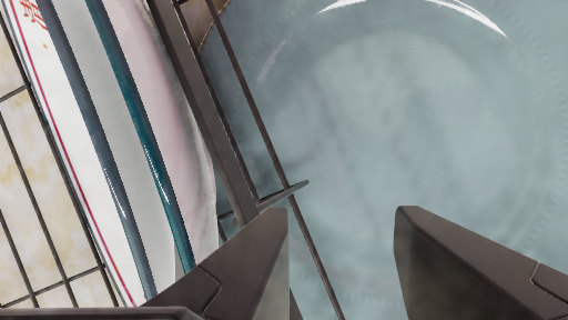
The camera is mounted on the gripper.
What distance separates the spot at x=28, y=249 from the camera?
35.6 centimetres
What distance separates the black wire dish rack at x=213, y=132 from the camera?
15.3 centimetres
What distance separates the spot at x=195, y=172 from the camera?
15.7 centimetres
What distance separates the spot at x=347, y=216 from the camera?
29.3 centimetres
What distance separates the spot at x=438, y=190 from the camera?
28.0 centimetres
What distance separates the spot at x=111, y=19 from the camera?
13.2 centimetres
